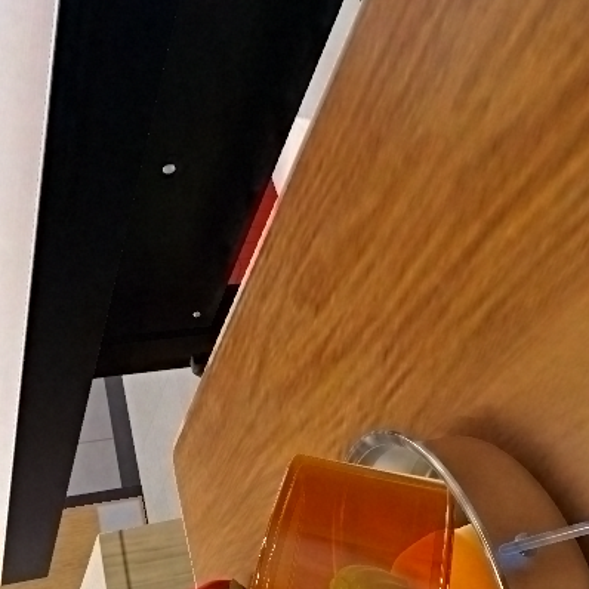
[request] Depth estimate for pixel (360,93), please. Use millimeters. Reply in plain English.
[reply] It's roughly 287 mm from the lens.
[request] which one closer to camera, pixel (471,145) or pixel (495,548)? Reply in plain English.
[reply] It looks like pixel (495,548) is nearer.
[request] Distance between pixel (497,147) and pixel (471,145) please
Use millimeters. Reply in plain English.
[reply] They're about 12 mm apart.
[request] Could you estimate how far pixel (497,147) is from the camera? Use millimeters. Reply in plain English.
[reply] Estimated at 220 mm.
